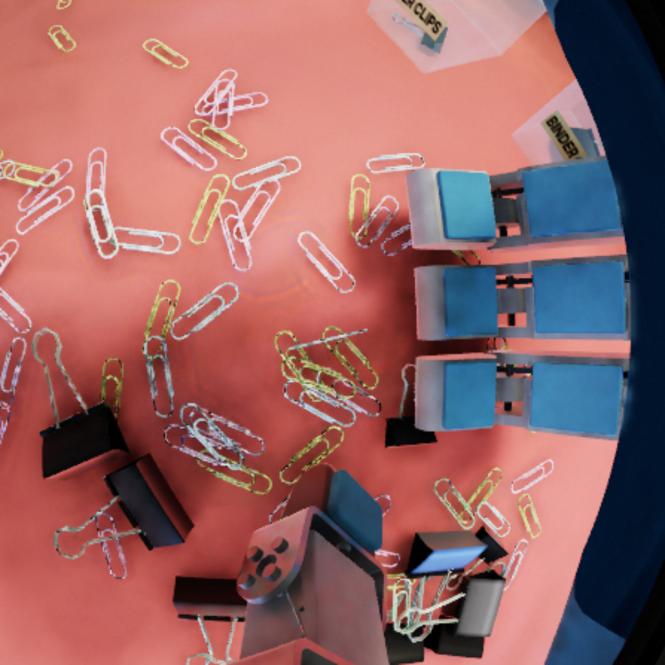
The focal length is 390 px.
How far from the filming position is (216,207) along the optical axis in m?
0.127

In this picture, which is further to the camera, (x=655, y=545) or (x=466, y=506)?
(x=466, y=506)

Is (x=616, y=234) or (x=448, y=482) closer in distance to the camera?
(x=616, y=234)

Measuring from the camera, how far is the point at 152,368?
117mm

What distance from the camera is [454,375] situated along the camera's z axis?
0.402 ft

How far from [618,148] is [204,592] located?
149 mm

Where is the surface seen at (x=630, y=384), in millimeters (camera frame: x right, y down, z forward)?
(13, 2, 13)

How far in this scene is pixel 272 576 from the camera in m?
0.070

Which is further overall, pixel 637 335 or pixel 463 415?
pixel 463 415

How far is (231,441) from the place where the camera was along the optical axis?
0.405ft

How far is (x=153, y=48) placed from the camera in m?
0.128

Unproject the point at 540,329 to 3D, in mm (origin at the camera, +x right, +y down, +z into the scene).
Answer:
(68, -1, 117)

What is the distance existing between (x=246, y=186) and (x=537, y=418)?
0.424 feet

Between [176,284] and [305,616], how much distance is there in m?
0.105

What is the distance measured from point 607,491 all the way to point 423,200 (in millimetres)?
115

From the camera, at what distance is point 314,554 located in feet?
0.256

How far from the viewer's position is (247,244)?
0.131 meters
